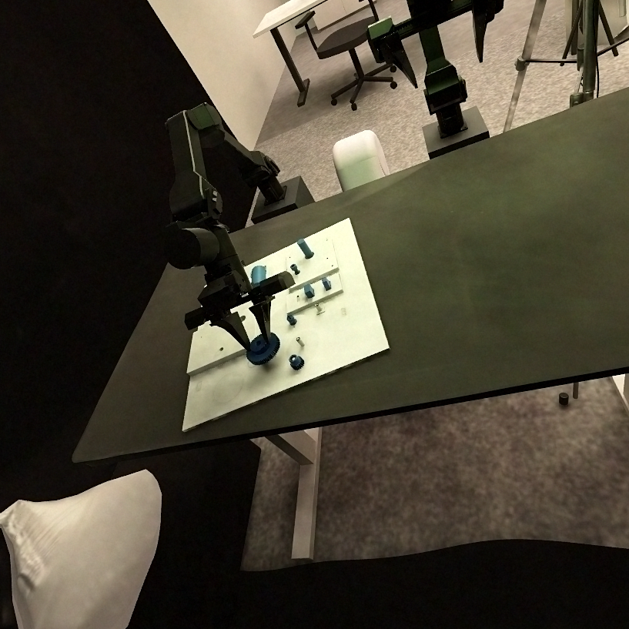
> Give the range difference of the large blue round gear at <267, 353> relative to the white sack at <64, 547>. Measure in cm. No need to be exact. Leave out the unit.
-43
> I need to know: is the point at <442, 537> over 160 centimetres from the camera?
No.
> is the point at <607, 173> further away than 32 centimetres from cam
Yes.
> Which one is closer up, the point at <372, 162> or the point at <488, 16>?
point at <488, 16>
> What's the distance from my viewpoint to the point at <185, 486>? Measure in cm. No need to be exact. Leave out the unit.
133
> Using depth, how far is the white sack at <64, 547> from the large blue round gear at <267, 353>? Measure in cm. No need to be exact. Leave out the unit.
88
